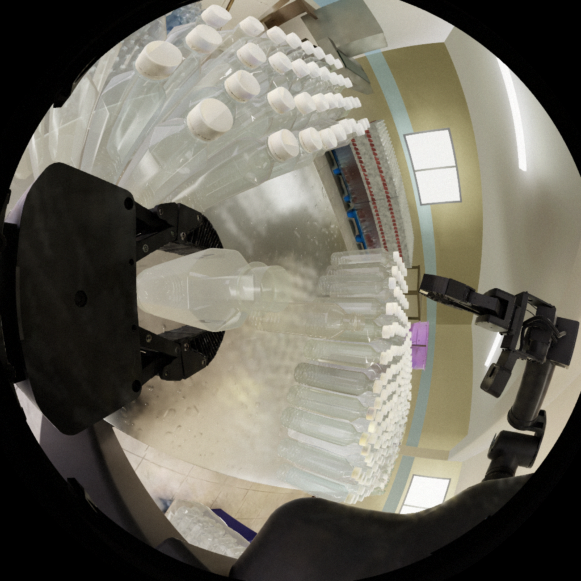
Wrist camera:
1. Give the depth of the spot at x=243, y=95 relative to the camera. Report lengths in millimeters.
I'd estimate 135 mm.
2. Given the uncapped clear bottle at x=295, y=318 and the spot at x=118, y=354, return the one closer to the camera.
The spot at x=118, y=354 is in front.
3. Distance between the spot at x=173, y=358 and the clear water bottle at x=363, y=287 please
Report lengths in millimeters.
They're about 521 mm apart.
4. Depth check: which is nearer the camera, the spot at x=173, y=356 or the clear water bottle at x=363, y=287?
The spot at x=173, y=356 sits closer.
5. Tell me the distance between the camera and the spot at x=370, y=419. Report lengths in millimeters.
That's 404 mm.
